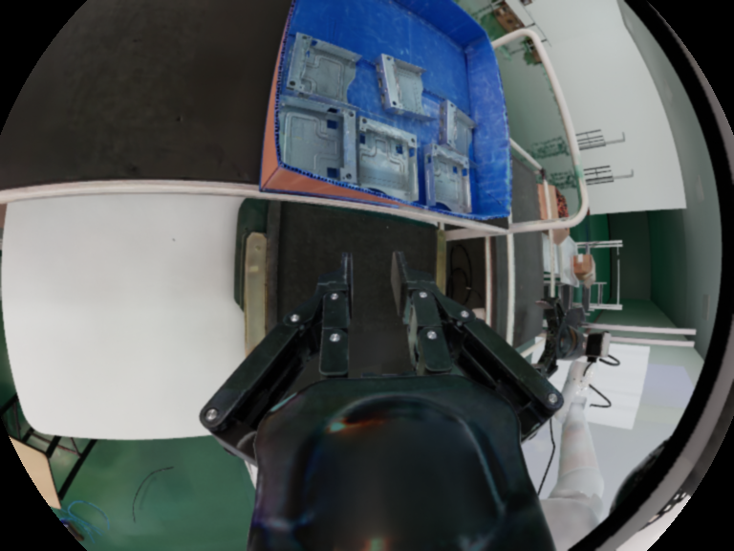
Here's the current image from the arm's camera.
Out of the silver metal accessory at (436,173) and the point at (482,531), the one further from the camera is the silver metal accessory at (436,173).
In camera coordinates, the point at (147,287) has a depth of 39.4 centimetres.
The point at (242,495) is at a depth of 110.1 centimetres.
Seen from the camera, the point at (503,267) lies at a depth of 107.7 centimetres.
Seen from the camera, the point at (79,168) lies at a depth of 16.2 centimetres.
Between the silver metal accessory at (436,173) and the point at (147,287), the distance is 58.1 centimetres.
